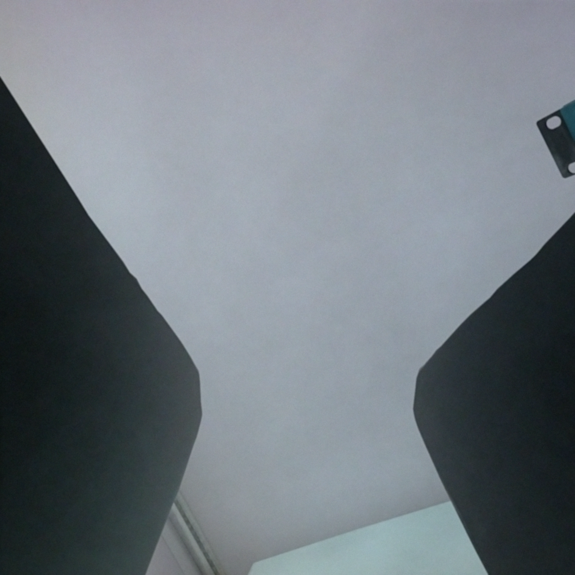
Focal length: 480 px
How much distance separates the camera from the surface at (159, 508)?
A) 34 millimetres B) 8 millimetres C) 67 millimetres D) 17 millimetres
C) 67 millimetres
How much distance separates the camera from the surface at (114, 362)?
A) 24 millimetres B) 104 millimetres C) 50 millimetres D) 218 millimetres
C) 50 millimetres
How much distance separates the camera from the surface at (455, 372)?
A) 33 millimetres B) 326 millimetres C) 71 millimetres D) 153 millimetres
C) 71 millimetres
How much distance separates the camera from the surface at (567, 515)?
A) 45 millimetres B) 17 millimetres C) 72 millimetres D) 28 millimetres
A) 45 millimetres
